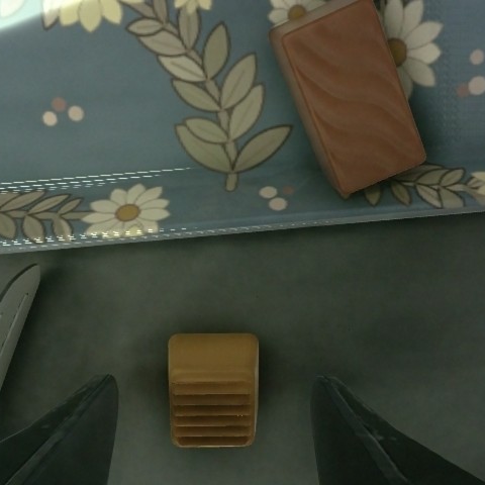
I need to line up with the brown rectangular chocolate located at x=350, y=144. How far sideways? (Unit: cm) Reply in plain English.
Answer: 2.8 cm right.
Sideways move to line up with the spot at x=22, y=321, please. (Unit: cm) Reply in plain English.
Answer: Something like 4.8 cm left.
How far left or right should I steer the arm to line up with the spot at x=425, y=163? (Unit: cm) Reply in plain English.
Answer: About 4.7 cm right.
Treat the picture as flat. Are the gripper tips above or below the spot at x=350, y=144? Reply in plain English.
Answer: The gripper tips appear below the spot at x=350, y=144 in the picture.
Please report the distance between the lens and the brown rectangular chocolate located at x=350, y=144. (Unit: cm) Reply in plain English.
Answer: Maybe 11.9 cm.
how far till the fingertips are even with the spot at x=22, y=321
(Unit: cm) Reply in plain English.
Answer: The spot at x=22, y=321 is 1.6 cm ahead.
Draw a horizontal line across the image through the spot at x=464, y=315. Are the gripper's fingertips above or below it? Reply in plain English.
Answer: In the image, the gripper's fingertips are below the spot at x=464, y=315.
